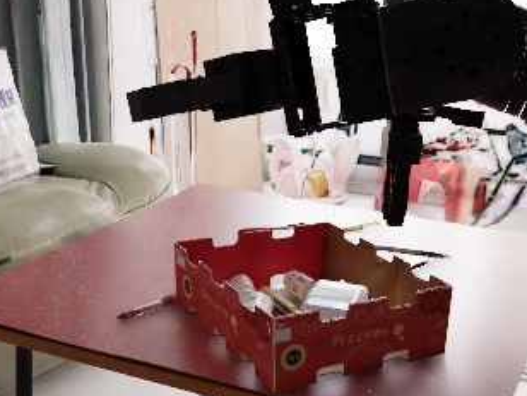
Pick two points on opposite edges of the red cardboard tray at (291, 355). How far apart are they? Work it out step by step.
True size ~ 32.6 cm
Edges: (200, 320), (453, 286)
Size in the image = sqrt((453 - 200)**2 + (320 - 286)**2) = 255 px
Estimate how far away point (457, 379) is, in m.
0.978
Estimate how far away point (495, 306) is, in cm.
120.1
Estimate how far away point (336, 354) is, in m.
0.954
